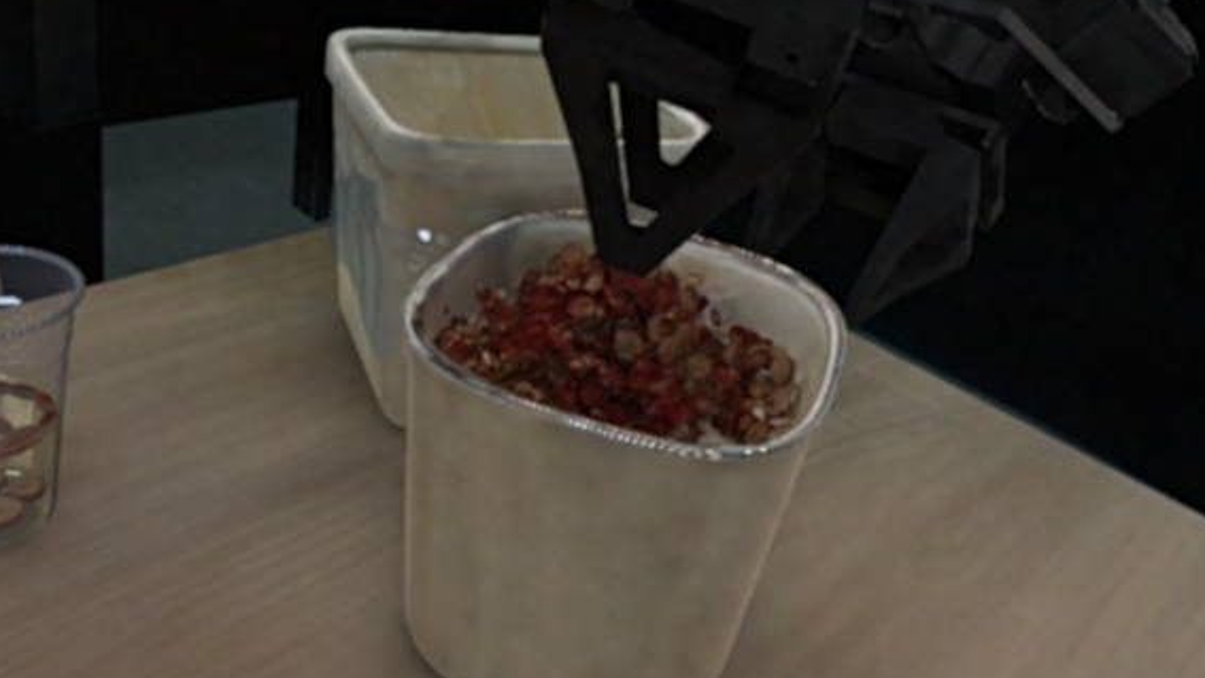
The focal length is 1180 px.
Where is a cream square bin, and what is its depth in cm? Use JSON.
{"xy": [436, 192], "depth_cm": 48.7}
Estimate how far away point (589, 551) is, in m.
0.369
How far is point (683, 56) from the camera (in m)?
0.261
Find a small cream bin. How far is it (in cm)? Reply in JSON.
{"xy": [519, 509], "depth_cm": 36.9}
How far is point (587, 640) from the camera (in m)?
0.385
